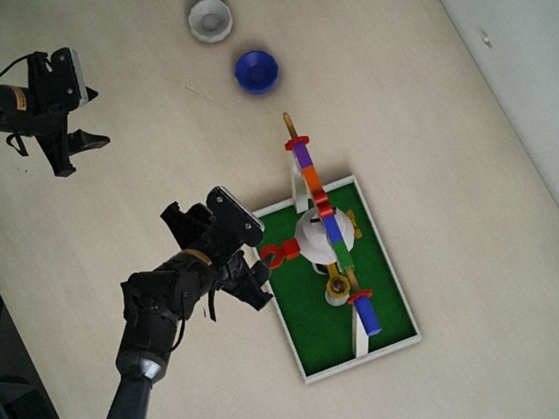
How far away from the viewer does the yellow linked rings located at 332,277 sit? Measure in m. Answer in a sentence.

The yellow linked rings located at 332,277 sit 2.58 m from the camera.

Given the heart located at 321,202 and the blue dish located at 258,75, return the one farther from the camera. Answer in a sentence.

Seen from the camera, of the heart located at 321,202 and the blue dish located at 258,75 the further one is the blue dish.

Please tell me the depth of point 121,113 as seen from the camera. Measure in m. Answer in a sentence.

The z-distance from the camera to point 121,113 is 2.71 m.

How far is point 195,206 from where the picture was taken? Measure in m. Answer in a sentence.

Along the camera's viewing axis, point 195,206 is 2.38 m out.

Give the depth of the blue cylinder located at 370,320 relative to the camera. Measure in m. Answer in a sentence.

The image puts the blue cylinder located at 370,320 at a depth of 2.31 m.

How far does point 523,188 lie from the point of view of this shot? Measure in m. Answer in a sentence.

The z-distance from the camera to point 523,188 is 2.66 m.

